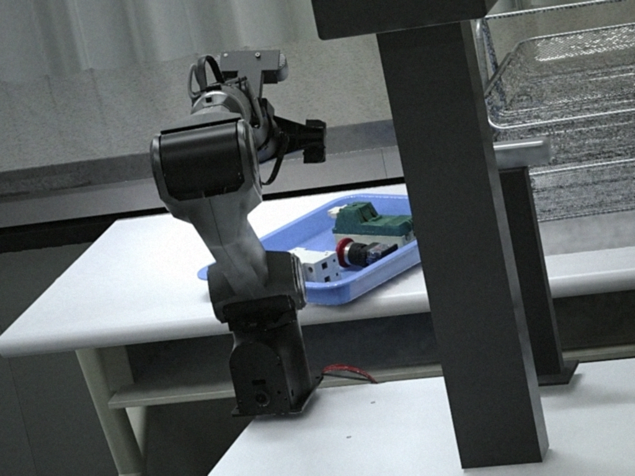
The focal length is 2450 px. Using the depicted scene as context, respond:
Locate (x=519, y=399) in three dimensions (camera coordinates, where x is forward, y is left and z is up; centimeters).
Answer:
(233.1, -19.2, -15.3)

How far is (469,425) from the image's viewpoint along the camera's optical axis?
2353 mm

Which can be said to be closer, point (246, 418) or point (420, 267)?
point (420, 267)

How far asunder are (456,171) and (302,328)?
40.39 inches

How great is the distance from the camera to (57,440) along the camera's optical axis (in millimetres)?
3660

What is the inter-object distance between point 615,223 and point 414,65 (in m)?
0.838

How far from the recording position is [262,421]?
8.576ft

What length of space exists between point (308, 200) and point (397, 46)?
117.5 centimetres

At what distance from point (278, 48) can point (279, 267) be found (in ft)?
4.729

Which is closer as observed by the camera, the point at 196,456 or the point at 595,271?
the point at 595,271

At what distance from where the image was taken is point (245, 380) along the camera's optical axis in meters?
2.589

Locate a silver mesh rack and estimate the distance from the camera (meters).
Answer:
(481, 24), 3.052 meters

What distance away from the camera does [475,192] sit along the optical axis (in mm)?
2274

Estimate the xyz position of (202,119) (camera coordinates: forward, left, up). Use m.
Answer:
(2.384, 0.112, 0.115)

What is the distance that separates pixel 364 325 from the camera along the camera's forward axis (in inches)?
127.13

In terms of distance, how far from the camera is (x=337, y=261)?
3.012 meters

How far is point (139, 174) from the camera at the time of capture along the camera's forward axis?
136.77 inches

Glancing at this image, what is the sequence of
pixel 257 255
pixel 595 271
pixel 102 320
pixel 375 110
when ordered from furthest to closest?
pixel 375 110 > pixel 102 320 > pixel 595 271 > pixel 257 255
